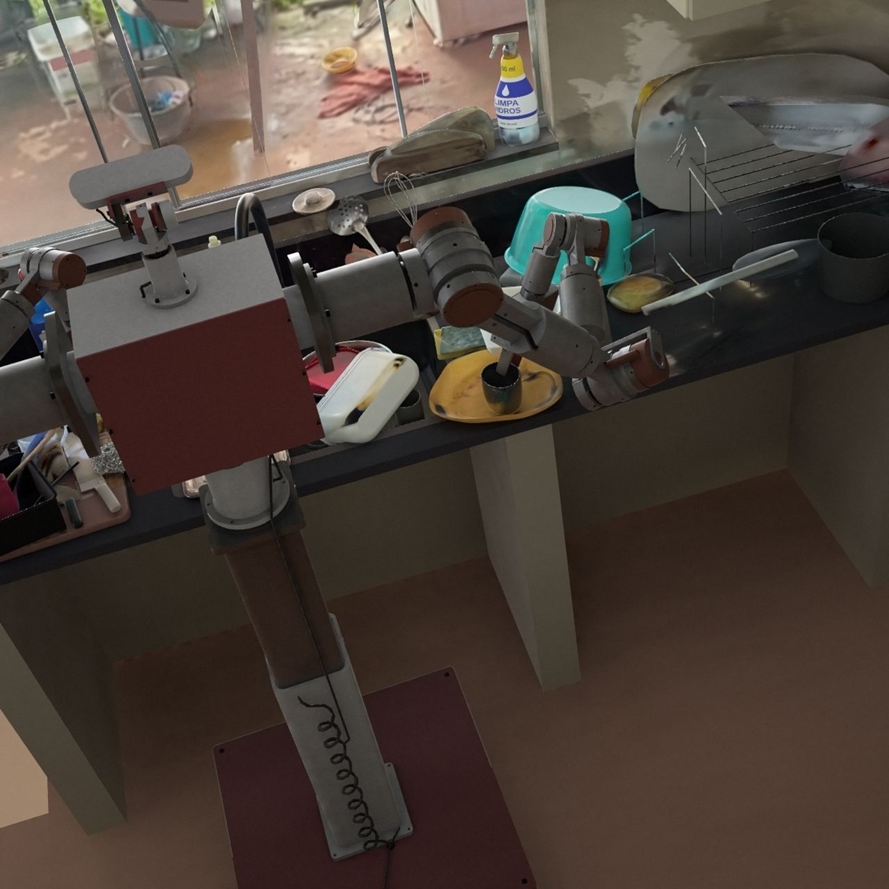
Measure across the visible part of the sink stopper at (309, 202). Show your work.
Real size ≈ 9.4 cm
Edges: (293, 208), (334, 194)
Apparent size = √((334 - 293)² + (208 - 194)²) = 43 px
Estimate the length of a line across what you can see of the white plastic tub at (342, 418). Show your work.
Real size ≈ 23.3 cm
Edges: (327, 444), (399, 354)
Apparent size = √((399 - 327)² + (444 - 354)²) = 115 px
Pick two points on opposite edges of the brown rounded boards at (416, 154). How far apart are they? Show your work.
Real size ≈ 24.5 cm
Edges: (370, 166), (483, 138)
Apparent size = √((483 - 370)² + (166 - 138)²) = 116 px
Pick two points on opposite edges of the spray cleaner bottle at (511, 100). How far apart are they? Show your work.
Real size ≈ 8.7 cm
Edges: (494, 102), (536, 98)
Apparent size = √((536 - 494)² + (102 - 98)²) = 42 px
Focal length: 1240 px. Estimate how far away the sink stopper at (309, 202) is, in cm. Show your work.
Distance = focal length · real size / apparent size = 1240 · 9.4 / 43 = 271.1 cm
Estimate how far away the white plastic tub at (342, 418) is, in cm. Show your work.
Distance = focal length · real size / apparent size = 1240 · 23.3 / 115 = 251.2 cm
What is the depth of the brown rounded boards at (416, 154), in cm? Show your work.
Distance = focal length · real size / apparent size = 1240 · 24.5 / 116 = 261.9 cm
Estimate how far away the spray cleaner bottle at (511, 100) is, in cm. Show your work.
Distance = focal length · real size / apparent size = 1240 · 8.7 / 42 = 256.9 cm
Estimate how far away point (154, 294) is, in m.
1.666
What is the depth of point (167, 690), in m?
3.319
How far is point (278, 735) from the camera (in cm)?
279.9
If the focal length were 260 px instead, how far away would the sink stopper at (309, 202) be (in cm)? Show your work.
Distance = focal length · real size / apparent size = 260 · 9.4 / 43 = 56.8 cm
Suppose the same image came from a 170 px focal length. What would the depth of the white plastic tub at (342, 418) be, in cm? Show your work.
Distance = focal length · real size / apparent size = 170 · 23.3 / 115 = 34.4 cm
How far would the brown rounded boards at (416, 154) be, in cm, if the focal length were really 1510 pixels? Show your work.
Distance = focal length · real size / apparent size = 1510 · 24.5 / 116 = 318.9 cm
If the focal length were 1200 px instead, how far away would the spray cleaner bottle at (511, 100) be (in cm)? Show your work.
Distance = focal length · real size / apparent size = 1200 · 8.7 / 42 = 248.6 cm
